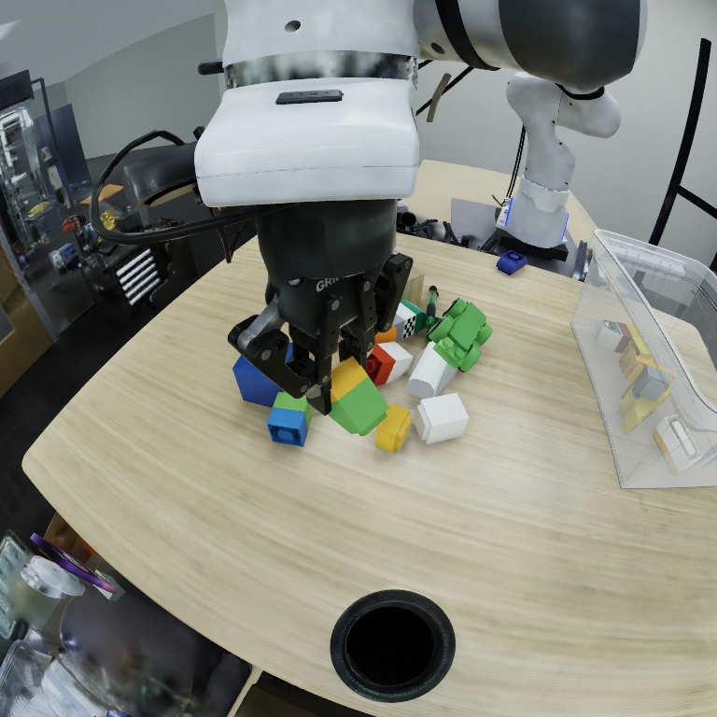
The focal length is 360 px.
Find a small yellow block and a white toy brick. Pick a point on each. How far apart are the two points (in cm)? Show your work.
Small yellow block: pixel (397, 429), depth ≈ 31.6 cm
White toy brick: pixel (447, 423), depth ≈ 32.3 cm
Offset in the image plane ≈ 4.8 cm
Depth offset = 32.3 - 31.6 = 0.7 cm
Straight-line distance = √(offset in the image plane² + depth offset²) = √(4.8² + 0.7²) = 4.9 cm
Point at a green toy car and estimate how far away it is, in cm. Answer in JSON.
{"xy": [461, 336], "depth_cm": 39.4}
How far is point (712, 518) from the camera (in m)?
0.245
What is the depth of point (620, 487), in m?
0.294
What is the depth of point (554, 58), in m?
0.104
